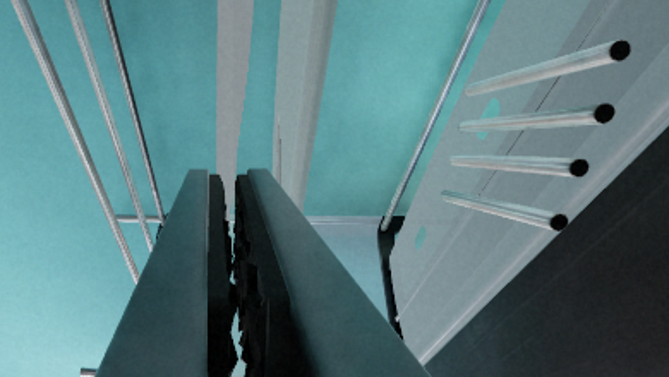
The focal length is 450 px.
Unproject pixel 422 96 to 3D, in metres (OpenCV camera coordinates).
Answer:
(0.096, -0.109, 0.629)

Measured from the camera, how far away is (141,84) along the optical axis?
0.55 metres

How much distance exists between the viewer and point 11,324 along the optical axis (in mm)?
1037

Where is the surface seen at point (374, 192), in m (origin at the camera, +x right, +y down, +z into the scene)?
(0.052, 0.011, 0.761)

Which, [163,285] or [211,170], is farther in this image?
[211,170]

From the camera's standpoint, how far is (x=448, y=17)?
55.4 cm

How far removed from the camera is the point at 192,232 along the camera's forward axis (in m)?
0.05

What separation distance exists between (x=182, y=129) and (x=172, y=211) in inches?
23.35

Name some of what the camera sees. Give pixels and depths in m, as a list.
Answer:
- silver rod (537, 167): 0.355 m

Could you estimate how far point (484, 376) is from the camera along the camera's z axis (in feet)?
2.27

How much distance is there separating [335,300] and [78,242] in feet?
2.96

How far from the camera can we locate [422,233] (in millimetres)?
861

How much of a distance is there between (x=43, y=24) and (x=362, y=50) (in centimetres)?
36.5

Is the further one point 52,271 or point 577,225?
point 52,271

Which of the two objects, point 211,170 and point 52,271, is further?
point 52,271

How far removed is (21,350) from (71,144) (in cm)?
100.2

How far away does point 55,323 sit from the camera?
3.426ft

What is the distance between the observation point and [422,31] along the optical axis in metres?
0.56
